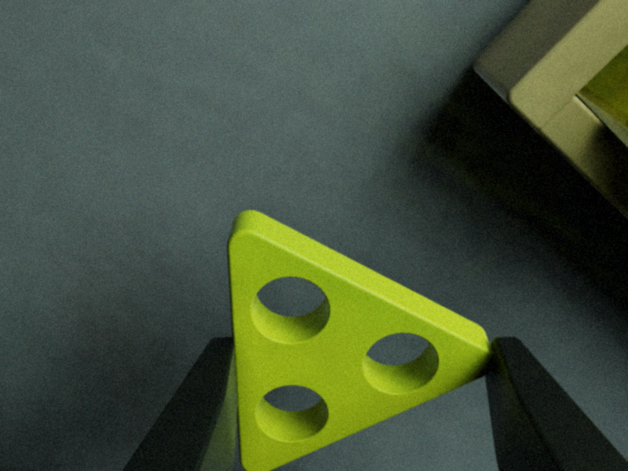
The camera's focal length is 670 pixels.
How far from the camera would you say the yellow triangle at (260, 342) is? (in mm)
Its depth is about 114 mm.
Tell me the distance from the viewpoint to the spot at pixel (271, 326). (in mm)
117 mm, roughly.
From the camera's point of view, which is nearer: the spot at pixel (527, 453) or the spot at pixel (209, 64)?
The spot at pixel (527, 453) is closer.
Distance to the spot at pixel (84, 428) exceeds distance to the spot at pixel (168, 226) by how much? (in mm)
Around 27 mm deeper.
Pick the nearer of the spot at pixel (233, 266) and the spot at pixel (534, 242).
Pretty sure it's the spot at pixel (233, 266).
